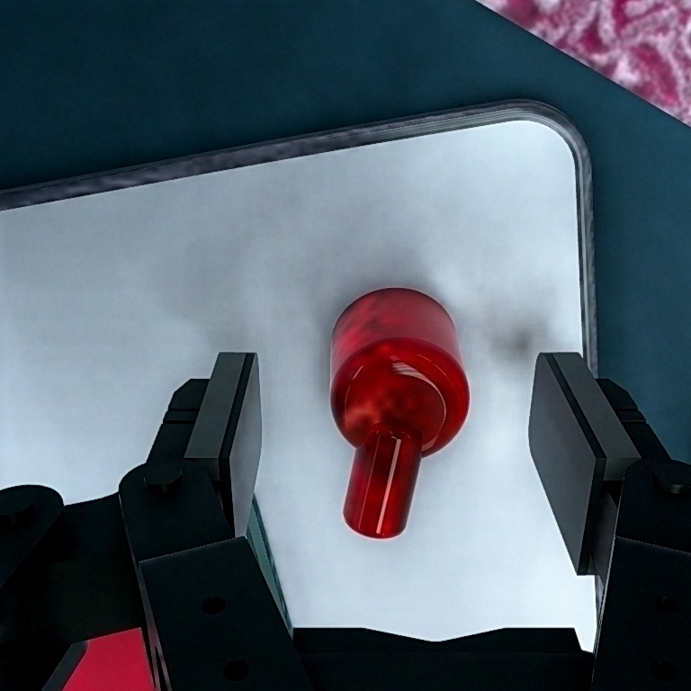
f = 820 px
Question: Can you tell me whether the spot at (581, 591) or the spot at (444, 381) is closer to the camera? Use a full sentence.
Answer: Of the spot at (581, 591) and the spot at (444, 381), the shallower in depth is the spot at (444, 381).

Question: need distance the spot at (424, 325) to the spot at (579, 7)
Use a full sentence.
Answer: The distance separating the spot at (424, 325) and the spot at (579, 7) is roughly 6.3 cm.

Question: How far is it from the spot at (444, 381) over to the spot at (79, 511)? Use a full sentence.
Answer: The real-world distance between the spot at (444, 381) and the spot at (79, 511) is approximately 6.5 cm.

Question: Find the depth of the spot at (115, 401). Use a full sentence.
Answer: In camera coordinates, the spot at (115, 401) has a depth of 17.8 cm.

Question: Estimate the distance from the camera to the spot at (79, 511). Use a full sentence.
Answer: The depth of the spot at (79, 511) is 11.4 cm.

